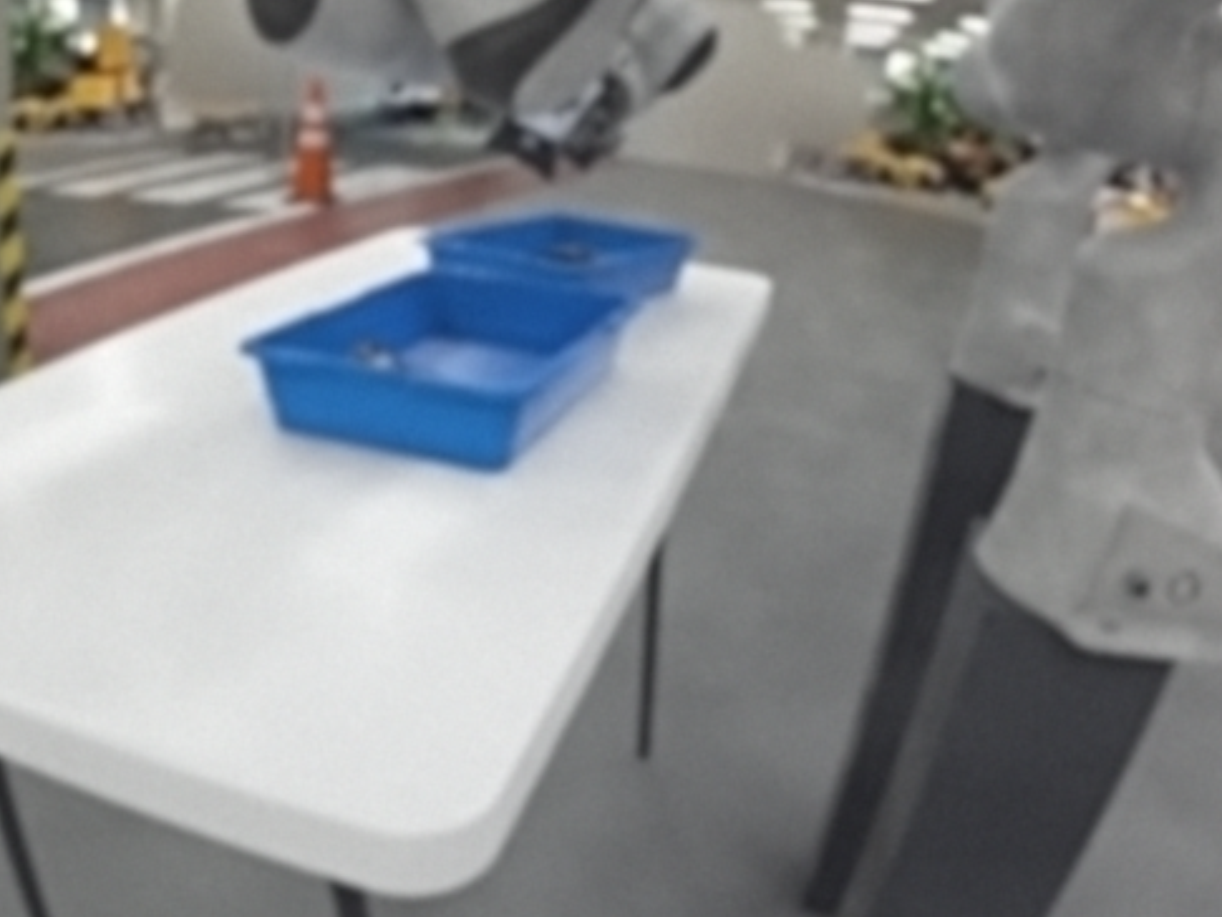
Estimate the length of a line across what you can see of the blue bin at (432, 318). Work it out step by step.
Physical size ≈ 29.4 cm
Opposite edges: (240, 340), (594, 389)
Apparent size = √((594 - 240)² + (389 - 340)²) = 357 px
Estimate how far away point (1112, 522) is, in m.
0.499
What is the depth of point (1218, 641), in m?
0.506
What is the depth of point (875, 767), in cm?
120.4
